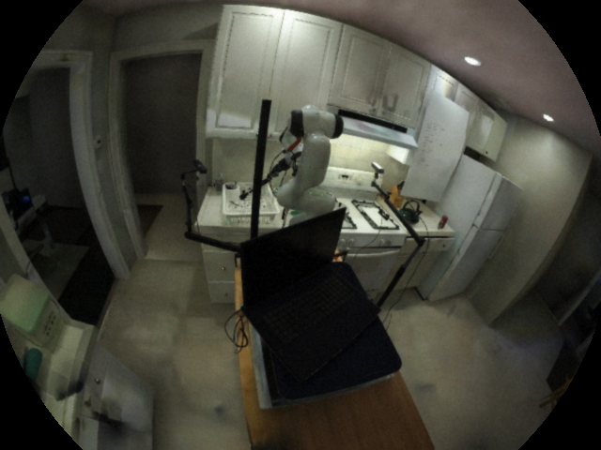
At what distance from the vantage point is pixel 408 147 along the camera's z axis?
1.36 m

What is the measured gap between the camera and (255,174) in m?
0.62

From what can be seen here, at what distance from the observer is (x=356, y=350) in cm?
55.8

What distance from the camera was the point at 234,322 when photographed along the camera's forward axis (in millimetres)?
1648

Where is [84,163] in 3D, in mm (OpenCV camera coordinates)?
(-1637, -465, 993)

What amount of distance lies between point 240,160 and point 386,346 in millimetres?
1595

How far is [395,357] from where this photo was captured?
0.54 m

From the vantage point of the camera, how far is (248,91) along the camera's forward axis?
3.626ft

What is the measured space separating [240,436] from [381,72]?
102.99 inches

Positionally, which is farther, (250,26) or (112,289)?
(112,289)

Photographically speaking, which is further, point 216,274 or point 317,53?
point 216,274

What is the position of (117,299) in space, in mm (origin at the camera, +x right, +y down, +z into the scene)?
(-1752, 716, 1458)

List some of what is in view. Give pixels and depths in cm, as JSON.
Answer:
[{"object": "cabinet door", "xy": [248, 44], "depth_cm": 92.9}, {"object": "laptop", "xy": [300, 292], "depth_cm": 69.3}]

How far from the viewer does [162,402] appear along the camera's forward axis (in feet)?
2.99

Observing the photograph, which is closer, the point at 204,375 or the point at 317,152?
the point at 317,152

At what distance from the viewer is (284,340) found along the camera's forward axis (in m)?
0.53

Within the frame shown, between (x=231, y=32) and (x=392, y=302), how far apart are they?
274.3 centimetres

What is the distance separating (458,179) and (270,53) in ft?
6.57
